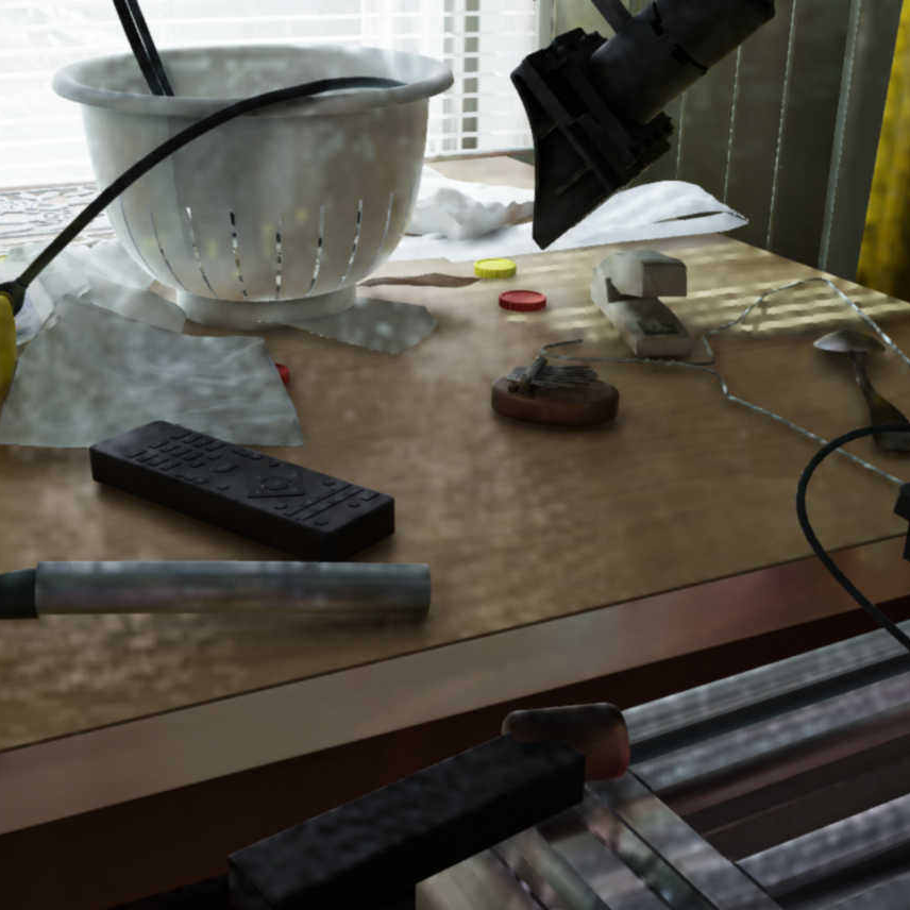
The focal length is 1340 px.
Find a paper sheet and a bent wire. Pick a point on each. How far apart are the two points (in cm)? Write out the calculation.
Paper sheet: pixel (175, 385), depth ≈ 76.8 cm
Bent wire: pixel (811, 435), depth ≈ 72.1 cm
Offset across the image ≈ 35.3 cm
Depth offset = 76.8 − 72.1 = 4.7 cm
Distance = √(offset across the image² + depth offset²) = √(35.3² + 4.7²) = 35.6 cm
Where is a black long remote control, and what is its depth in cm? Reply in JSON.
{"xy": [159, 449], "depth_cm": 66.5}
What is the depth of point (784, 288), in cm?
97.9
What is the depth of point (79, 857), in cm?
53.7
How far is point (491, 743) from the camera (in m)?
0.372
